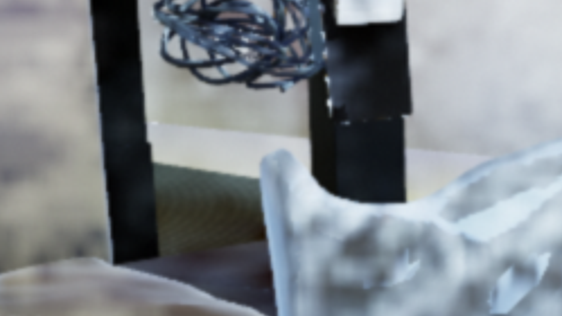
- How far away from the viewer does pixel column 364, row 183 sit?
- 0.83 meters
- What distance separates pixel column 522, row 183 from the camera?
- 0.27 meters
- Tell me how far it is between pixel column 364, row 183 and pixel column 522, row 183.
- 0.57 meters
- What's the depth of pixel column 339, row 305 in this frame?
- 0.26 meters
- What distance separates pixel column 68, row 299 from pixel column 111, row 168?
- 1.13 meters
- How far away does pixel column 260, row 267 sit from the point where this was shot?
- 1.42 meters
